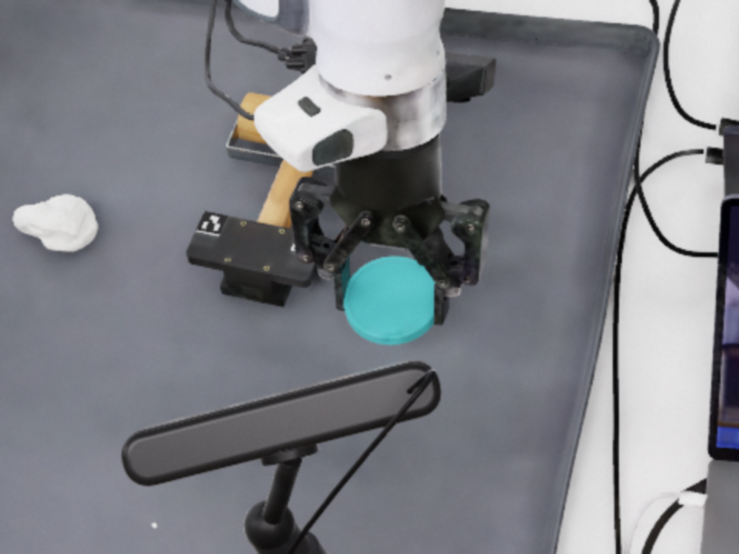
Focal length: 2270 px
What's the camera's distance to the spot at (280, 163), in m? Roughly 1.83 m.
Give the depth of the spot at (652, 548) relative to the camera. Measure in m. Maybe 1.62 m.
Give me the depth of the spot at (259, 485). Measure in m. 1.69 m or so.
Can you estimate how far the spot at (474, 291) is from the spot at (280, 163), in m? That's roughly 0.20 m.
